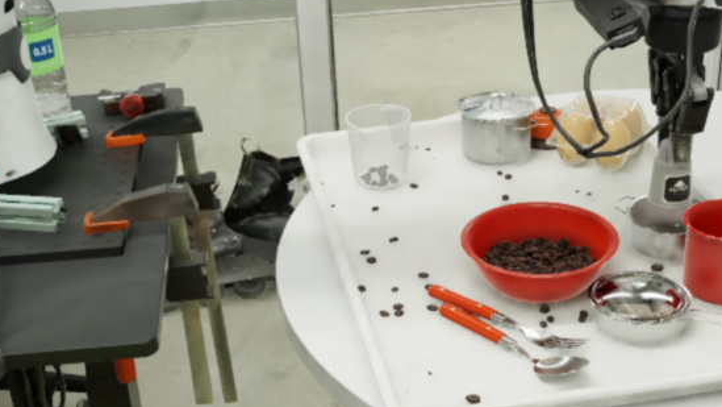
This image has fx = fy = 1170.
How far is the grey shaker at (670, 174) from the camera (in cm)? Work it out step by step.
Actual span ~ 4.1 cm
Opposite edges: (652, 171), (691, 178)
Span in the image = sqrt((691 - 652)**2 + (178 - 171)**2) = 40 px
Depth = focal length * actual span / span in the image = 1170 * 4.1 / 40 = 119.9 cm
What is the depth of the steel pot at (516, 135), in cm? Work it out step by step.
Actual span ~ 8.8 cm
Opposite edges: (461, 137), (529, 140)
Span in the image = sqrt((529 - 461)**2 + (140 - 137)**2) = 68 px
Depth = focal length * actual span / span in the image = 1170 * 8.8 / 68 = 151.4 cm
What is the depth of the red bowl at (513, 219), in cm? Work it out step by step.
Actual span ~ 15.1 cm
Opposite edges: (465, 252), (615, 252)
Span in the image = 615 - 465 = 150 px
Depth = focal length * actual span / span in the image = 1170 * 15.1 / 150 = 117.8 cm
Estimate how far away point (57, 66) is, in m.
1.348
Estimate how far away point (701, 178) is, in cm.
145.3
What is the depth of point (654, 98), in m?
1.263
